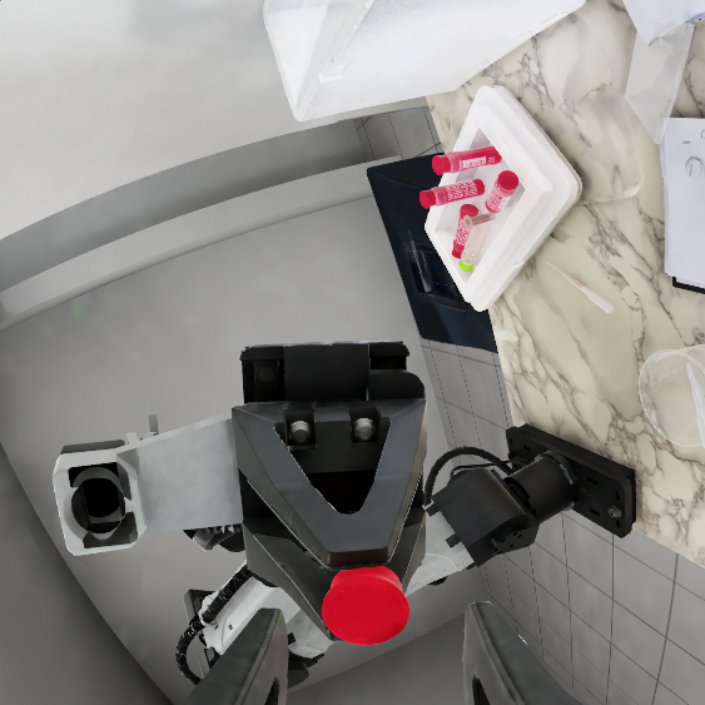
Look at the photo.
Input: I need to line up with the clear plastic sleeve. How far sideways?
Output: 0.179 m right
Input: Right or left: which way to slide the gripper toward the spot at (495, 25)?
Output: right
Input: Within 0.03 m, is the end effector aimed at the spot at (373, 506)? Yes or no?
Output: yes
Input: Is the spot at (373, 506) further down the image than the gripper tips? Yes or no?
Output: no
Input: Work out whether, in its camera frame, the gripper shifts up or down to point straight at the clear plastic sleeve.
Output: up
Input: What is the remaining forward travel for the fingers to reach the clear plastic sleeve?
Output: ~0.217 m
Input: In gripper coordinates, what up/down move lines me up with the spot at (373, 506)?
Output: 0.013 m up
